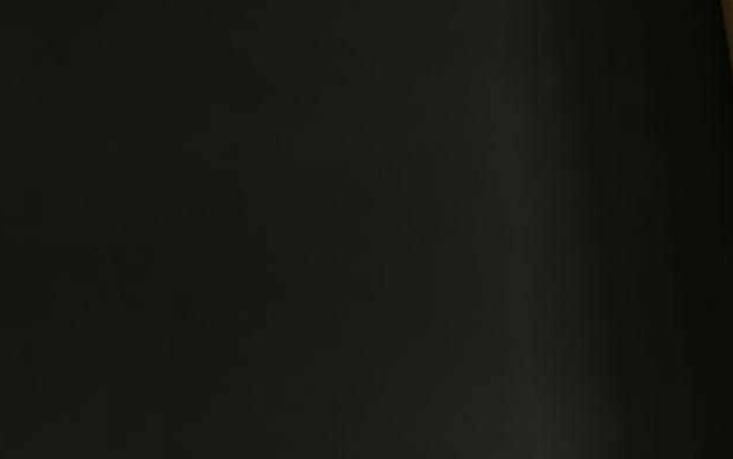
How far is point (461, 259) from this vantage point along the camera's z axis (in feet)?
0.661

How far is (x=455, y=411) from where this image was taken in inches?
7.62

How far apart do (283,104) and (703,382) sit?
6.4 centimetres

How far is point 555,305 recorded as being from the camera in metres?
0.200

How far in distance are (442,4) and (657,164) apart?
0.118 feet

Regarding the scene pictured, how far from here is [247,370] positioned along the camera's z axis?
0.195 meters

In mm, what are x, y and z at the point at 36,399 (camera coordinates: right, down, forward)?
(-40, 21, 192)

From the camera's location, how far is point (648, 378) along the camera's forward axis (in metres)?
0.196

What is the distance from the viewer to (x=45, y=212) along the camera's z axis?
20.2 centimetres

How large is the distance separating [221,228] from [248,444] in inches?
1.12

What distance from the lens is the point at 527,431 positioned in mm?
193

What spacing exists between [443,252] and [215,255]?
2.9 cm

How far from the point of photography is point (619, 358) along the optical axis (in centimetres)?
19.7

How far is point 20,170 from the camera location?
204 millimetres

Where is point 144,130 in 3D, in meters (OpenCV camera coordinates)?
(-0.029, -0.013, 0.207)

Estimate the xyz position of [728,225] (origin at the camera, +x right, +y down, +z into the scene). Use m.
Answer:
(0.046, -0.001, 0.205)

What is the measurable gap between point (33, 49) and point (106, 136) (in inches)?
0.65

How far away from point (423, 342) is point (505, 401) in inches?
0.48
